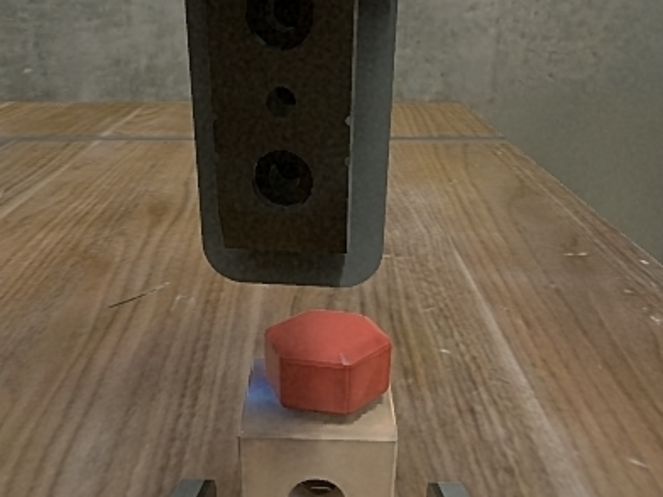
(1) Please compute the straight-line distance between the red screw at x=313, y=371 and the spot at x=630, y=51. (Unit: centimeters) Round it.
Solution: 88 centimetres
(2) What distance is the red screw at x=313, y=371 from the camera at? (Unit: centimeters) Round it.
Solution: 12 centimetres
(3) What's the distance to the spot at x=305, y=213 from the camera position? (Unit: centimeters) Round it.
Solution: 8 centimetres
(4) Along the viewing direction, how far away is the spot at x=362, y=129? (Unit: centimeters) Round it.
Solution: 8 centimetres
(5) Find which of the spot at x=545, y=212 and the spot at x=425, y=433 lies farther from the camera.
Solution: the spot at x=545, y=212
